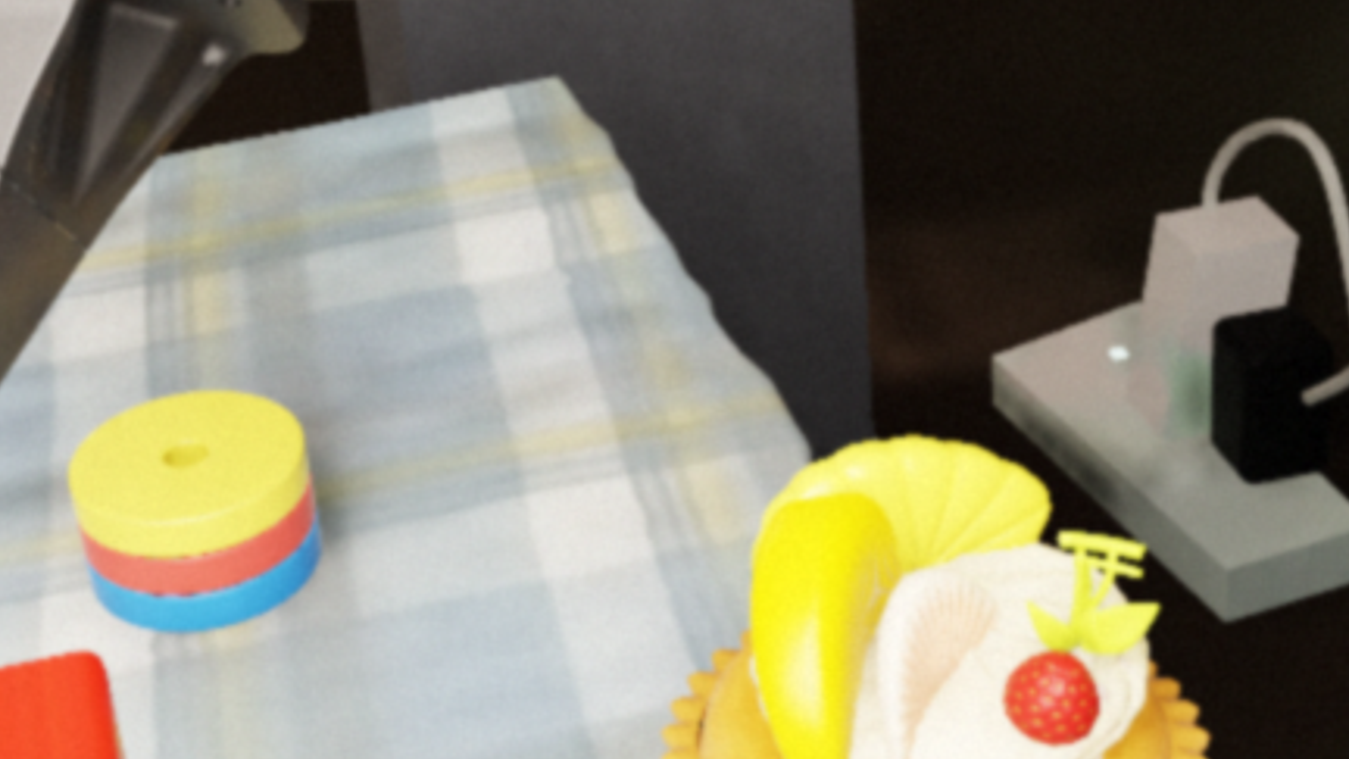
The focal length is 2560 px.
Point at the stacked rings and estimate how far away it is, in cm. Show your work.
Location: (167, 495)
Edge pixels: (72, 497), (305, 451)
Size in the image = sqrt((305 - 72)^2 + (497 - 451)^2) = 237 px
True size: about 4.2 cm
Depth = focal length * true size / size in the image = 2560 * 4.2 / 237 = 45.4 cm
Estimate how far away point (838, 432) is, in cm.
86.1
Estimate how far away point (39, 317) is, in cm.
31.6
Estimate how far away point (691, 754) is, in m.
0.356
